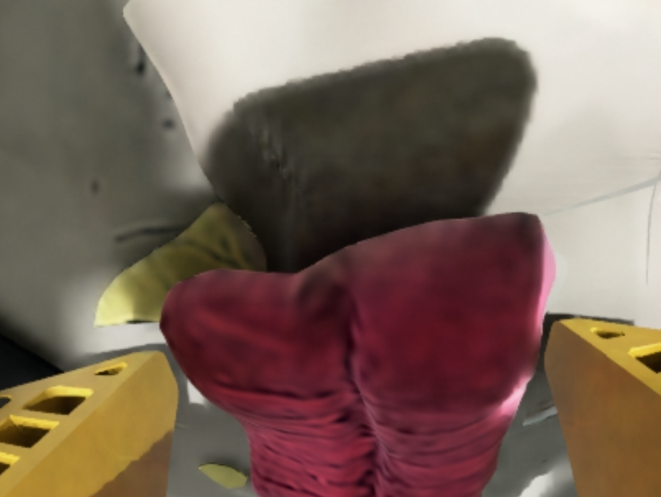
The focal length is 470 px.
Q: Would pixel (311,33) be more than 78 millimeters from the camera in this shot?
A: No
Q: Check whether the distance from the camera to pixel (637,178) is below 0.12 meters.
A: Yes
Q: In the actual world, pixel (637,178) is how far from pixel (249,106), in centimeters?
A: 6.8 centimeters
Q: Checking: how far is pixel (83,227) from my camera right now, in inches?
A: 3.4 inches
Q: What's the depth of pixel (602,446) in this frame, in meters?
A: 0.069 meters
